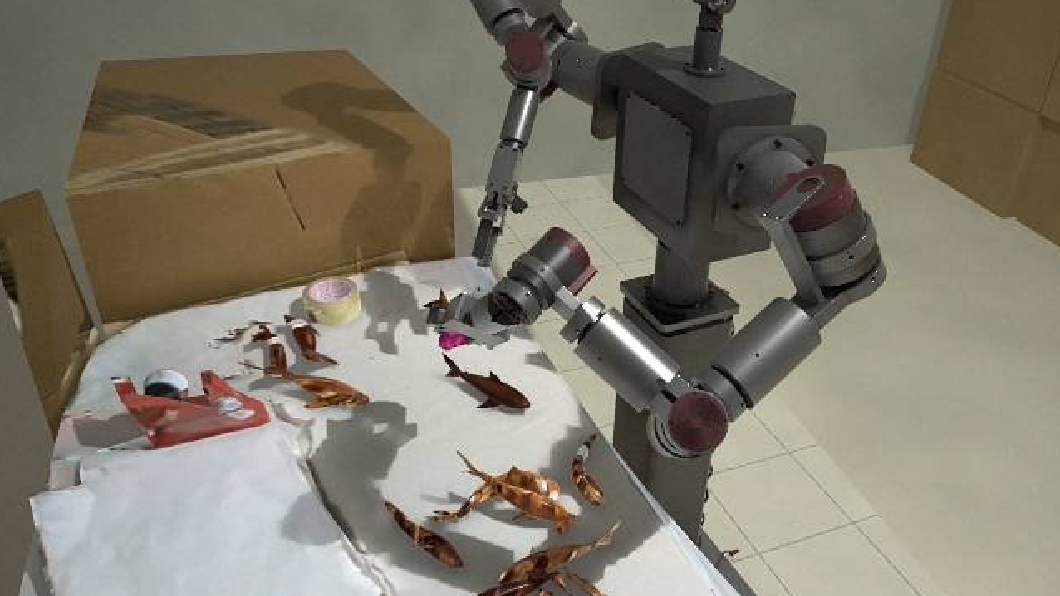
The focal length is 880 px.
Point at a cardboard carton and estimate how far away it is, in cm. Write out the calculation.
Pixel: (331, 200)
Edge pixels: (85, 263), (453, 214)
Size in the image = √((453 - 85)² + (263 - 214)²) = 371 px
Actual size ≈ 70.3 cm
Depth = focal length · actual size / size in the image = 880 · 70.3 / 371 = 166.7 cm
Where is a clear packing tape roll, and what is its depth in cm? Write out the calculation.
Pixel: (324, 301)
Edge pixels: (304, 306), (358, 297)
Size in the image = √((358 - 304)² + (306 - 297)²) = 55 px
Actual size ≈ 10.2 cm
Depth = focal length · actual size / size in the image = 880 · 10.2 / 55 = 163.2 cm
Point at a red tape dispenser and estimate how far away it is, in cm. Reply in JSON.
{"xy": [158, 402], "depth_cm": 133.6}
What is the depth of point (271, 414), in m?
1.45
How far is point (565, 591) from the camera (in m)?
1.18
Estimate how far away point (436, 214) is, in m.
1.90
